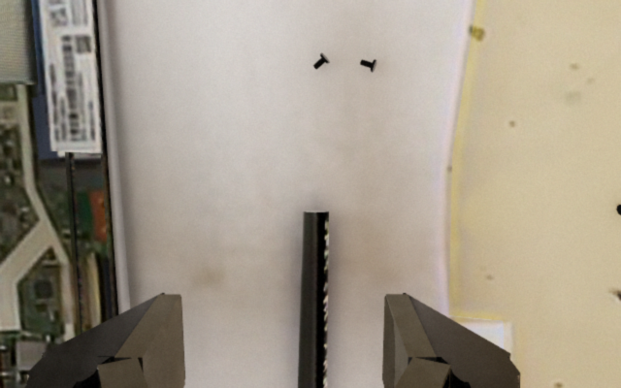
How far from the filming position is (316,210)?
199 millimetres

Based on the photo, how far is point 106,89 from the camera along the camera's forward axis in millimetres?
180

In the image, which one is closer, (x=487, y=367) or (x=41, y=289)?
(x=487, y=367)

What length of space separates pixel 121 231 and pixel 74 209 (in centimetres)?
1.8

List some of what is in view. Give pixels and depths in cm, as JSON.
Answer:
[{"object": "black screwdriver", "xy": [315, 360], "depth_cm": 19.7}]

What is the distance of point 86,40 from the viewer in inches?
6.91

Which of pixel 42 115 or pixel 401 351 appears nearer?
pixel 401 351

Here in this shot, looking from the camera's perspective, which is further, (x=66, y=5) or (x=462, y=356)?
(x=66, y=5)

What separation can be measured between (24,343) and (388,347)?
0.124m

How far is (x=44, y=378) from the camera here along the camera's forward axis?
0.112 metres

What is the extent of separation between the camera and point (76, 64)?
0.176 meters

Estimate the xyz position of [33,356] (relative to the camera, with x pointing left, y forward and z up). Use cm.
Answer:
(9.3, 18.9, -5.5)

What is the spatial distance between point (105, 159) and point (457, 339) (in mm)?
120

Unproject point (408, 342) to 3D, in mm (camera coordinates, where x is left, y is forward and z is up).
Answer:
(-22, 126, -33)

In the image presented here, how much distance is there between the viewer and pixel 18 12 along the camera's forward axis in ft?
0.592

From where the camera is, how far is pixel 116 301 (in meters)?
0.184

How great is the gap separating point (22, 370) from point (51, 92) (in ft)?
0.306

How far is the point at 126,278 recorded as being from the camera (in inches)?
7.88
